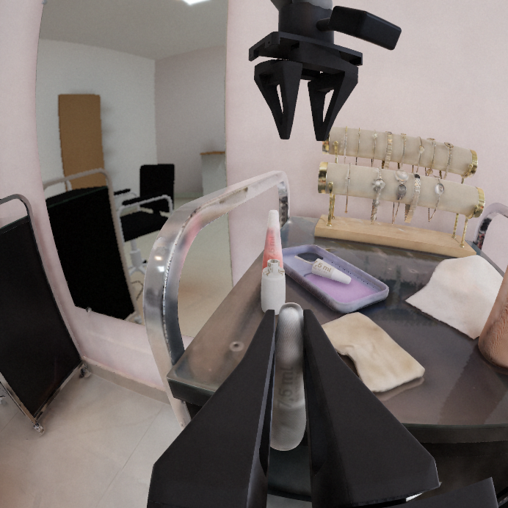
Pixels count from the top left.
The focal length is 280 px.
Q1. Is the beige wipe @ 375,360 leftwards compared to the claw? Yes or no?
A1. No

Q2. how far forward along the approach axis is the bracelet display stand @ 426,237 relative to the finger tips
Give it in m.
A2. 0.319 m

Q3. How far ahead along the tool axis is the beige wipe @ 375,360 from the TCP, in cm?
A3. 3.4 cm

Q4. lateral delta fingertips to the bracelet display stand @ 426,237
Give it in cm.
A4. Right 25.8 cm

